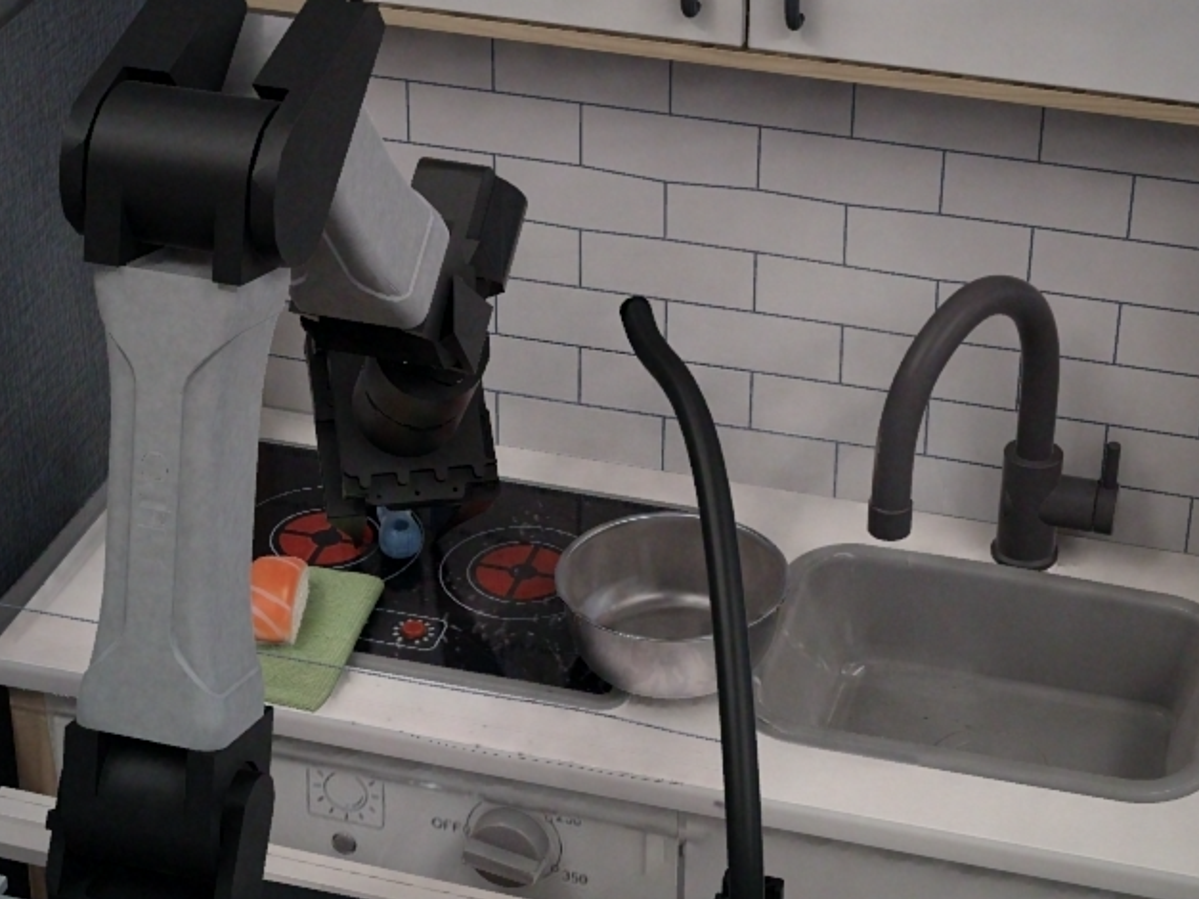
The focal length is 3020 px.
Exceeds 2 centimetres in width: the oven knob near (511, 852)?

Yes.

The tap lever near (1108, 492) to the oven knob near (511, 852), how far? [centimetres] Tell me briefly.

Estimated: 37 centimetres.

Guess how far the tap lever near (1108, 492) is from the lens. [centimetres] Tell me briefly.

That's 161 centimetres.

